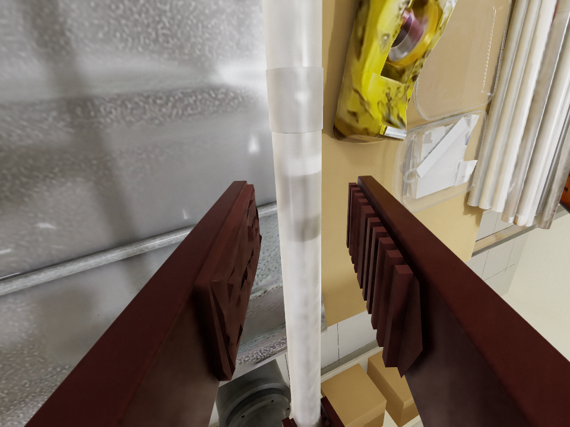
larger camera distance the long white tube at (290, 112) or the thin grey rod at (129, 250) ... The thin grey rod.
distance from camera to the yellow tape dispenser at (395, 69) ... 23.7 centimeters.
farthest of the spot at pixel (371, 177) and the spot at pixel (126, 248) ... The spot at pixel (126, 248).
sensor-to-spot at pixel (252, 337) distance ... 31.7 centimeters.
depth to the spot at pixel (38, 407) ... 24.7 centimeters.
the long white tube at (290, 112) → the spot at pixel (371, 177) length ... 2.8 centimeters.
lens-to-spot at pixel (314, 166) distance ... 7.9 centimeters.
